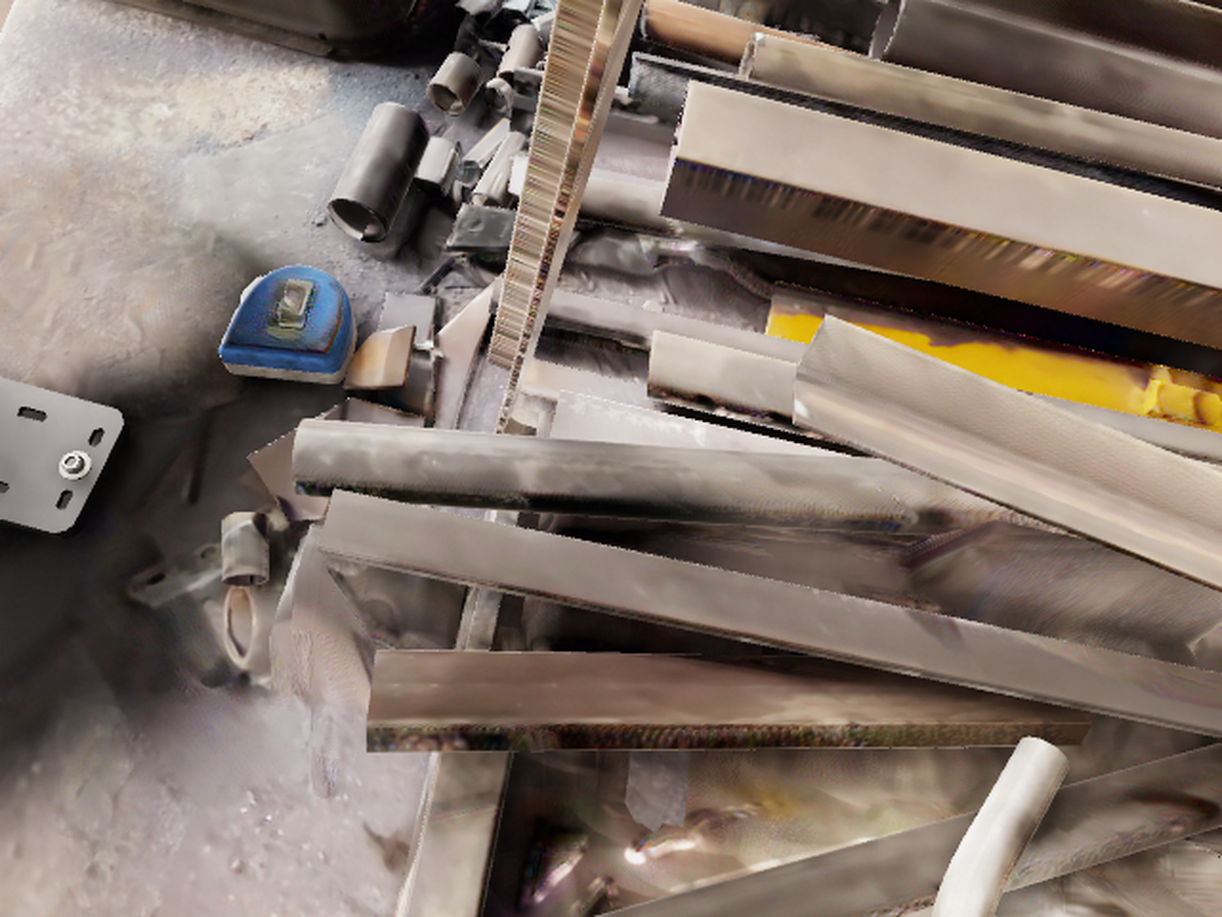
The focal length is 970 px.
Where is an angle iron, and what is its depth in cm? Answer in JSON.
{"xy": [1131, 501], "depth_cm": 41.8}
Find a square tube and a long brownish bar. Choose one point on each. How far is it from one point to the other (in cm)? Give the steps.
Square tube: pixel (860, 184), depth ≈ 48.7 cm
Long brownish bar: pixel (514, 709), depth ≈ 40.8 cm
Offset across the image ≈ 29.3 cm
Depth offset = 48.7 - 40.8 = 7.9 cm
Total distance = √(offset across the image² + depth offset²) = √(29.3² + 7.9²) = 30.3 cm
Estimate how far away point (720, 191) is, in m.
0.50
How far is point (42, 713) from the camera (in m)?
0.45
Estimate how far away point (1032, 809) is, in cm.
42.9
